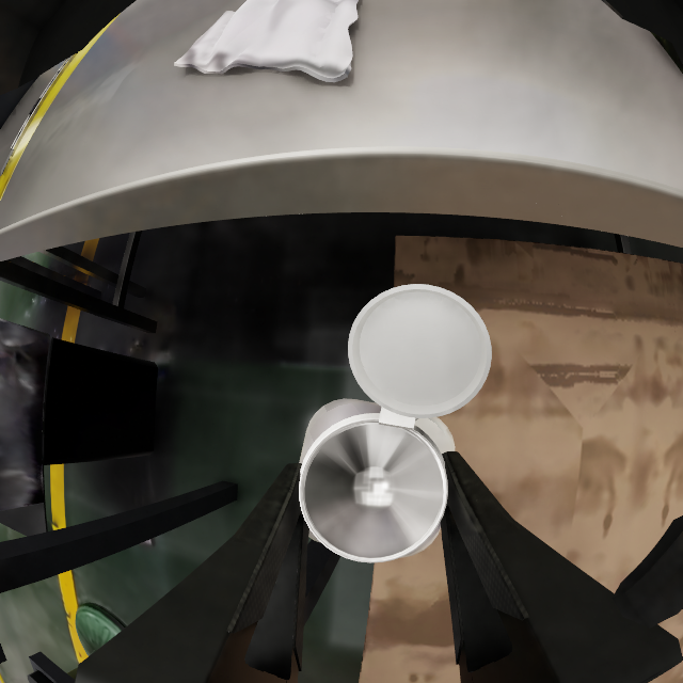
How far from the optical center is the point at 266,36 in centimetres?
12.6

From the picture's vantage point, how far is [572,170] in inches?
3.72

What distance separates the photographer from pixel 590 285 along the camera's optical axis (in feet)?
0.80

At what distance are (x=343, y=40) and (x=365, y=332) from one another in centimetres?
13.7

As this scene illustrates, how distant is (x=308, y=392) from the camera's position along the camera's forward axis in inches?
31.29

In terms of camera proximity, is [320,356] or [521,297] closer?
[521,297]

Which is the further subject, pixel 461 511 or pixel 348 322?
pixel 348 322

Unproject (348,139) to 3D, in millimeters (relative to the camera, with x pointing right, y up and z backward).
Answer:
(2, 71, -110)

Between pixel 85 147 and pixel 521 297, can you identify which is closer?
pixel 85 147

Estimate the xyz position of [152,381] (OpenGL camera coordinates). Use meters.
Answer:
(-0.510, -0.108, -0.851)

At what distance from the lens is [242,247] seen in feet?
2.98

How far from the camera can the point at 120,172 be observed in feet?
0.44

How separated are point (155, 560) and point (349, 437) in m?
1.09

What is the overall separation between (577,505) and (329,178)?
0.29m

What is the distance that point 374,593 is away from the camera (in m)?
0.23

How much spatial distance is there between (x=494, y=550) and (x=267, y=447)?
79.3 centimetres

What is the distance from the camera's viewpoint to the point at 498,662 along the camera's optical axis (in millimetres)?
42
